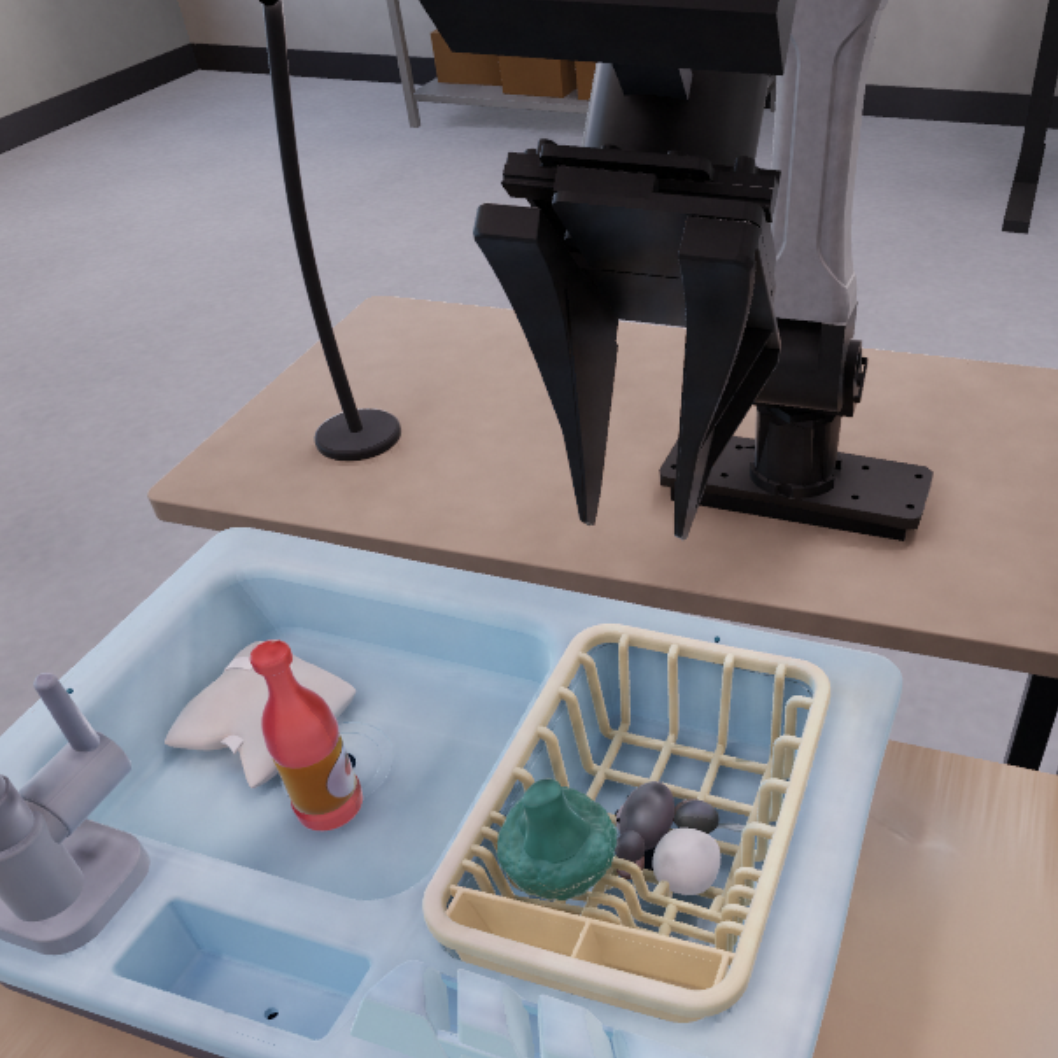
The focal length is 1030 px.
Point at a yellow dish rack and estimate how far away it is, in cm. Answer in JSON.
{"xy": [657, 983], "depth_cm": 37.3}
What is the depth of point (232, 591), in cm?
57.8
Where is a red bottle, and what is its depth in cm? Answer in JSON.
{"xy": [324, 790], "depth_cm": 48.7}
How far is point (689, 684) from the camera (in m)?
0.527
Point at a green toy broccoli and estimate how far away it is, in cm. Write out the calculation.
Position in the image: (578, 832)
Endpoints: (532, 894), (582, 793)
Apparent span = √((582 - 532)² + (894 - 793)²) = 113 px
Real span ≈ 4.6 cm
Depth = focal length · real span / apparent span = 1030 · 4.6 / 113 = 41.9 cm
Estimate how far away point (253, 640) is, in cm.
59.7
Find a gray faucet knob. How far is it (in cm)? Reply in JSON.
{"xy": [67, 776], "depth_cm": 40.0}
